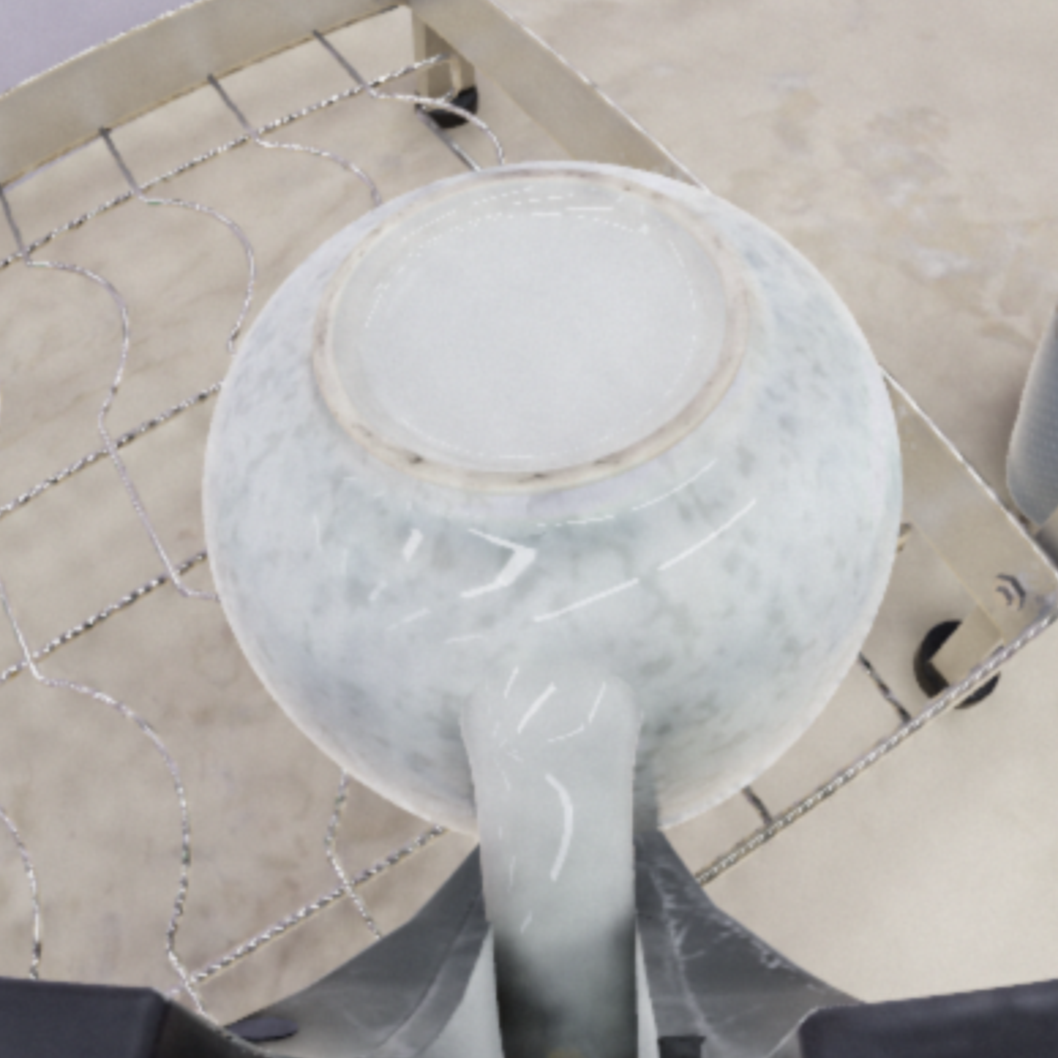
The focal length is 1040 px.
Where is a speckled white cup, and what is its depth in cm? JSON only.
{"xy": [530, 497], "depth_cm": 10.4}
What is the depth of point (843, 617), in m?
0.120
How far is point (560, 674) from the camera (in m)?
0.106
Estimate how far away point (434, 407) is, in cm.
11.2
